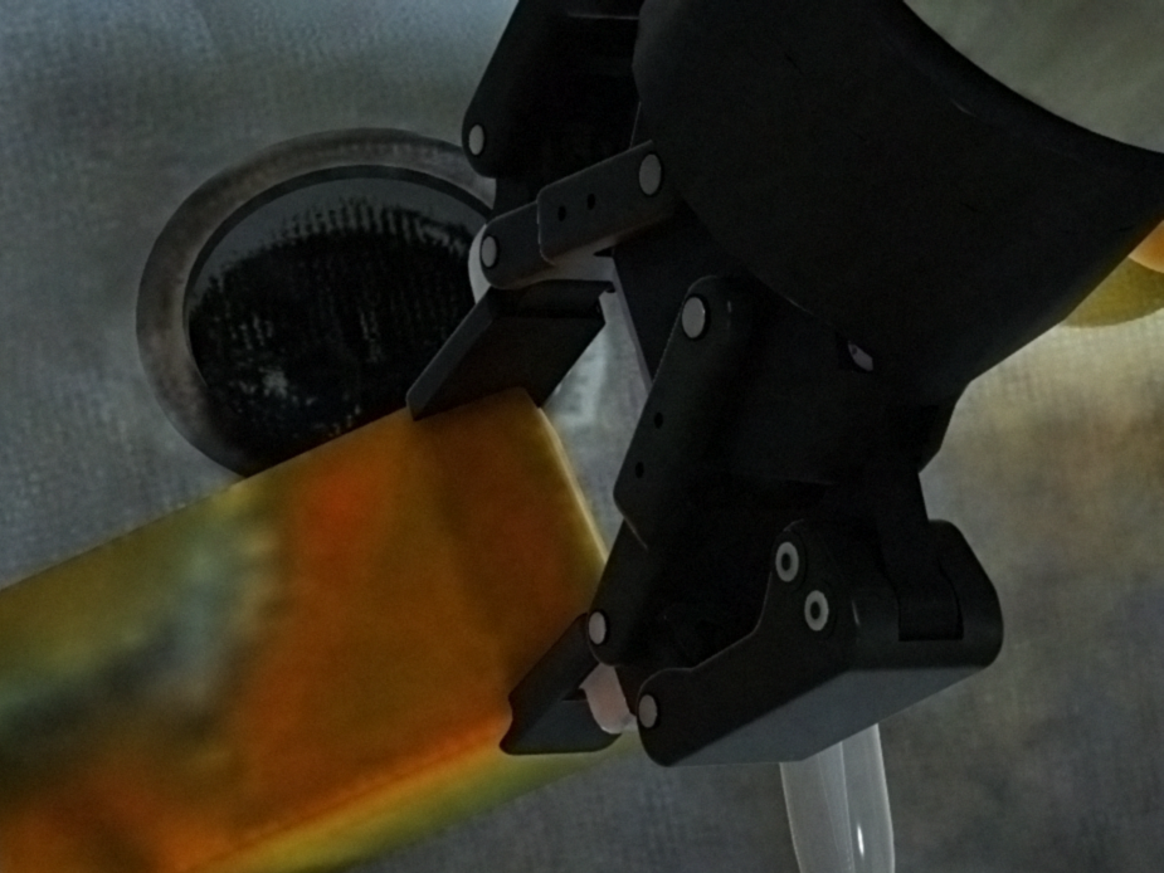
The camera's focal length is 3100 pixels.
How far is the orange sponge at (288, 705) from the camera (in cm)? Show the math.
Real span ≈ 7.0 cm
Edges: (200, 500), (357, 865)
Apparent span = √((357 - 200)² + (865 - 500)²) = 397 px
Distance = focal length × real span / apparent span = 3100 × 7.0 / 397 = 54.7 cm
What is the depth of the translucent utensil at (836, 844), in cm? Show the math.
Real span ≈ 2.0 cm
Edges: (795, 850), (893, 836)
Apparent span = √((893 - 795)² + (850 - 836)²) = 99 px
Distance = focal length × real span / apparent span = 3100 × 2.0 / 99 = 62.6 cm
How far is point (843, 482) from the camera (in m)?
0.436
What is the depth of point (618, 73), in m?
0.505
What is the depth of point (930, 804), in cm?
64.0
